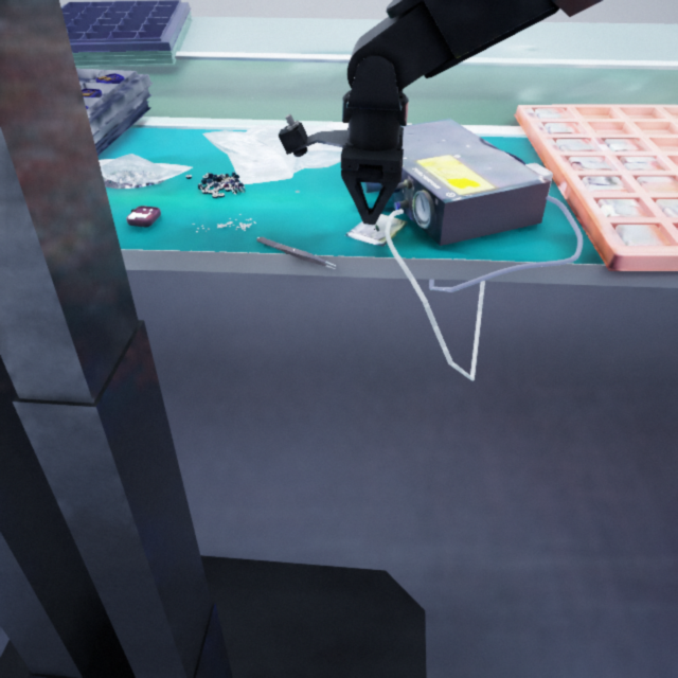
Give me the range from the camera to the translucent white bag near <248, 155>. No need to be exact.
approx. 95cm
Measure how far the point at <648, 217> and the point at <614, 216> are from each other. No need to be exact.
approx. 4cm
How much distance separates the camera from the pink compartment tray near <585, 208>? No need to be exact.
approx. 80cm
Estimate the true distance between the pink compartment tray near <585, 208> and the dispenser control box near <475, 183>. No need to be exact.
approx. 16cm
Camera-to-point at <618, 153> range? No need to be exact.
approx. 93cm
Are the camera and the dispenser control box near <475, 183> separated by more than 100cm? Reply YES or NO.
NO
